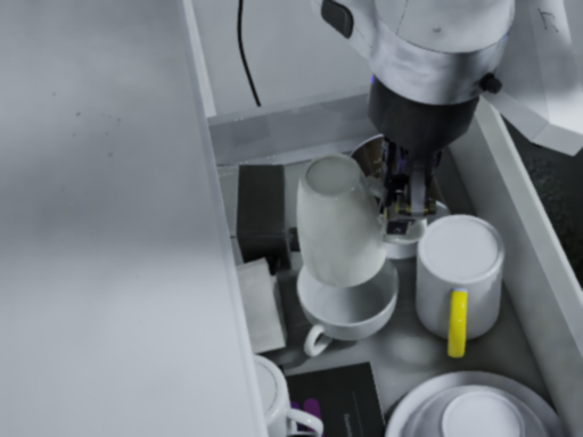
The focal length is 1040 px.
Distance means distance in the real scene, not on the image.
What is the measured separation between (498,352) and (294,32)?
102.9cm

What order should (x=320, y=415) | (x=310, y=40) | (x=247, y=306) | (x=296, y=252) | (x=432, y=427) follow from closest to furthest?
1. (x=432, y=427)
2. (x=320, y=415)
3. (x=247, y=306)
4. (x=296, y=252)
5. (x=310, y=40)

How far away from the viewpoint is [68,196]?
905mm

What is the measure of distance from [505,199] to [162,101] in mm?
334

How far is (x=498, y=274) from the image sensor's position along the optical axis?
949 mm

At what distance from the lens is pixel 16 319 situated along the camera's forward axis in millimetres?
827

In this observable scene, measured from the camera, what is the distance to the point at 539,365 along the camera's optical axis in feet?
3.21

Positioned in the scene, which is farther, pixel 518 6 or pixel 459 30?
pixel 518 6

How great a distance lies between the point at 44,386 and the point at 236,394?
14.7cm

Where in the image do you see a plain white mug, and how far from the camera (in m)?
(347, 198), 0.778 m

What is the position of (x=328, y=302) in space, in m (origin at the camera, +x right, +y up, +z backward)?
(0.037, -0.084, -1.039)

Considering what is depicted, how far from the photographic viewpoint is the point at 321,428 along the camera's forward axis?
89.9cm

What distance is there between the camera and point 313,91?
201.1 cm

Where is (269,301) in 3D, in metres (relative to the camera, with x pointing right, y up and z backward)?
(-0.022, -0.081, -1.019)

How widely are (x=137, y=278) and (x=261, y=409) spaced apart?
160 mm

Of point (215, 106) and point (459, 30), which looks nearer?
point (459, 30)

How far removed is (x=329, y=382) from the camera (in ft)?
3.21

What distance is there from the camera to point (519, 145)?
6.849 feet
